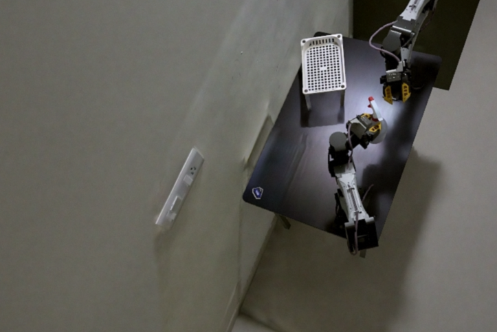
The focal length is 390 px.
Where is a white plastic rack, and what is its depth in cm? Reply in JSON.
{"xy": [304, 47], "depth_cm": 170.4}
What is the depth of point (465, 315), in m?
2.010
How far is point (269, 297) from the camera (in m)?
2.243
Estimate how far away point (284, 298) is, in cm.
222.2
